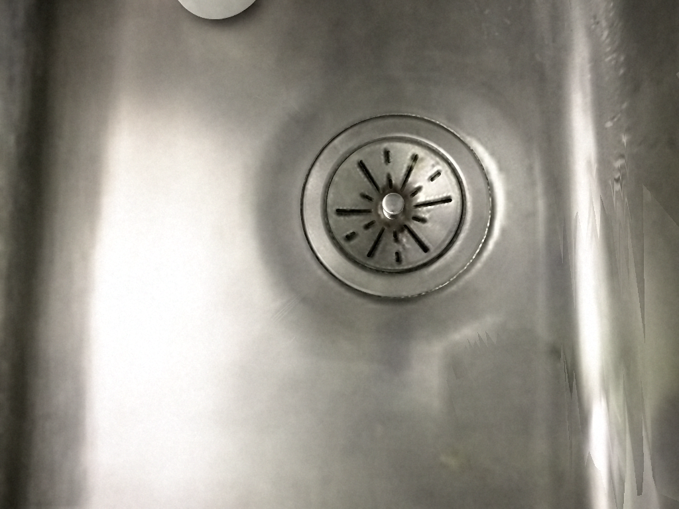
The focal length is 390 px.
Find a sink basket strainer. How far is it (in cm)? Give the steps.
Location: (373, 187)
Opposite edges: (346, 253), (442, 156)
Size in the image = √((442 − 346)² + (253 − 156)²) = 136 px
Physical size ≈ 8.4 cm
Distance = focal length × physical size / size in the image = 390 × 8.4 / 136 = 24.1 cm
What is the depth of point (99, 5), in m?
0.271
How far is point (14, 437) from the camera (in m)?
0.242
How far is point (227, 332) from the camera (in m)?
0.238
